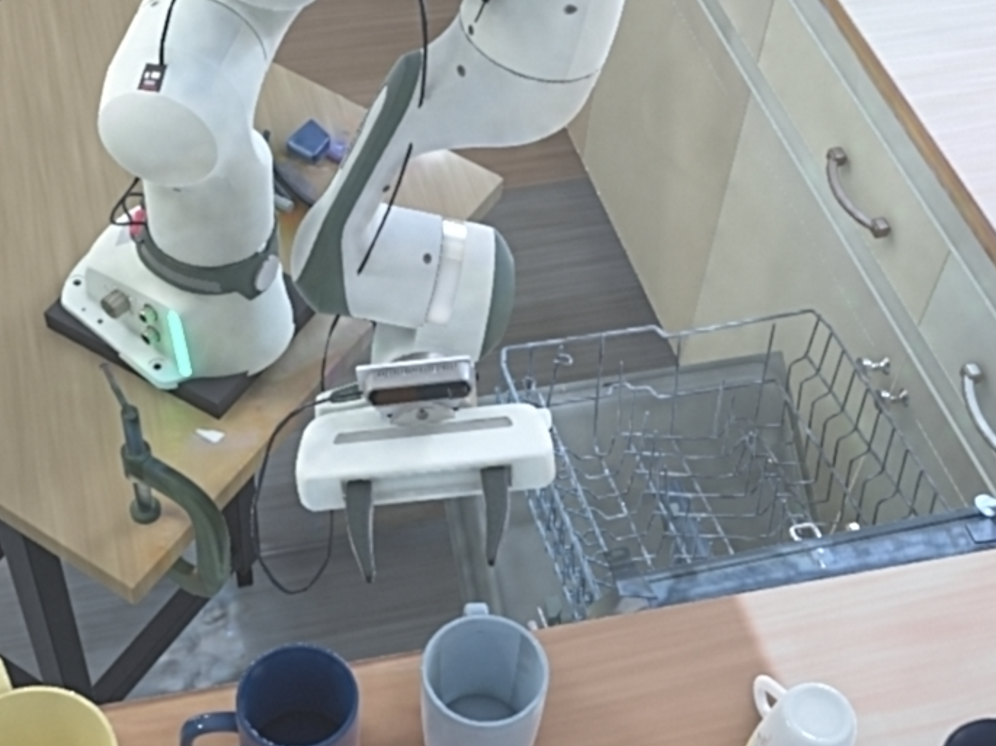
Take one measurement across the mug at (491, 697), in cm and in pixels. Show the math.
Physical size ≈ 8.2 cm
Opposite edges: (422, 697), (545, 697)
Apparent size = 545 - 422 = 123 px
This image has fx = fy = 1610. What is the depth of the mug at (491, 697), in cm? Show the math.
Distance = focal length × physical size / apparent size = 1610 × 8.2 / 123 = 107.3 cm
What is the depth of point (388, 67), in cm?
301.0
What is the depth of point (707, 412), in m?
1.890
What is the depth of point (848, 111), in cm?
179.5
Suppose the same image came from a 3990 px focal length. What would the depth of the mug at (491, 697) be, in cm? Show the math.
Distance = focal length × physical size / apparent size = 3990 × 8.2 / 123 = 266.0 cm
